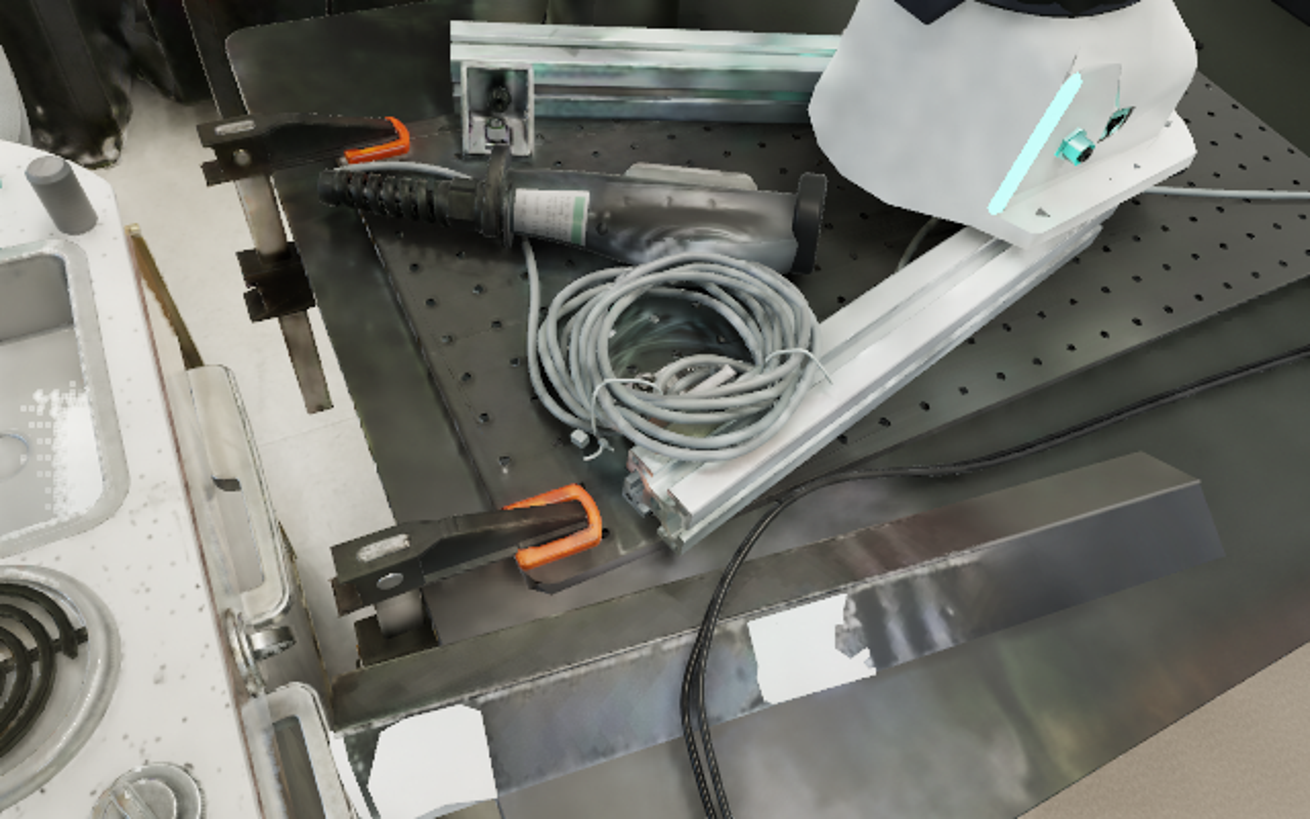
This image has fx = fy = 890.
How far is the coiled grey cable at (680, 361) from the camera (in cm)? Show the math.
Actual size: about 12.1 cm
Edge pixels: (556, 388), (820, 331)
Apparent size = sqrt((820 - 556)^2 + (388 - 331)^2) = 270 px
Distance from the camera = focal length * actual size / apparent size = 890 * 12.1 / 270 = 39.9 cm
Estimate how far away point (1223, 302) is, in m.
0.51
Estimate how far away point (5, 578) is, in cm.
48.1
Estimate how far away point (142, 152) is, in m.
1.49
